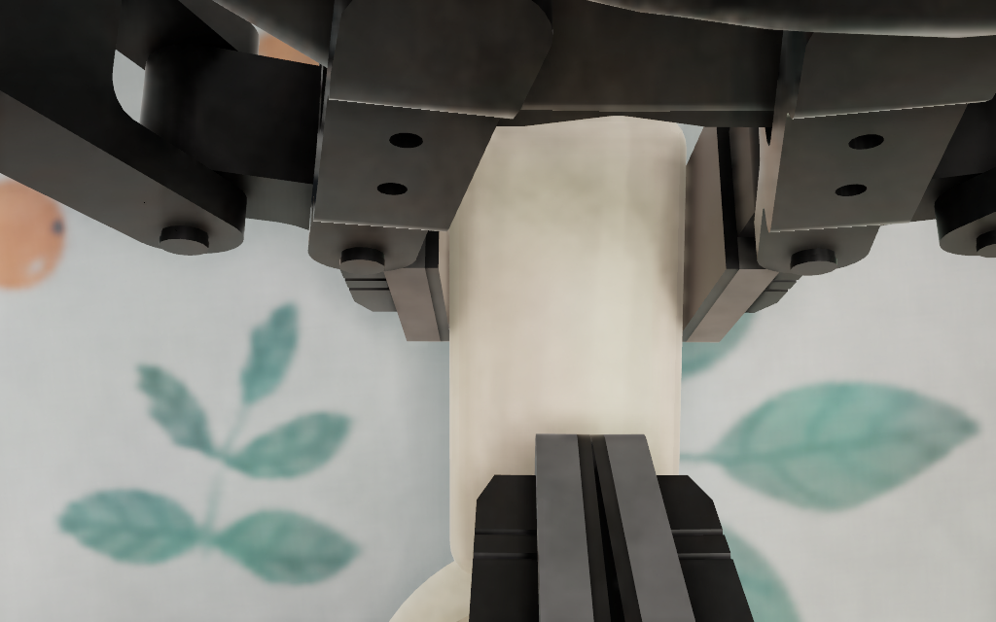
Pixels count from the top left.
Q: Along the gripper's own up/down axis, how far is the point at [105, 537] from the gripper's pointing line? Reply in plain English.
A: In the wrist camera image, the vertical offset of the point at [105, 537] from the gripper's pointing line is 5 cm down.
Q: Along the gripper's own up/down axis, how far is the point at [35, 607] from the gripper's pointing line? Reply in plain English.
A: In the wrist camera image, the vertical offset of the point at [35, 607] from the gripper's pointing line is 6 cm down.
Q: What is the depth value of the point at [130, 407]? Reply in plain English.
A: From the lens, the point at [130, 407] is about 19 cm away.
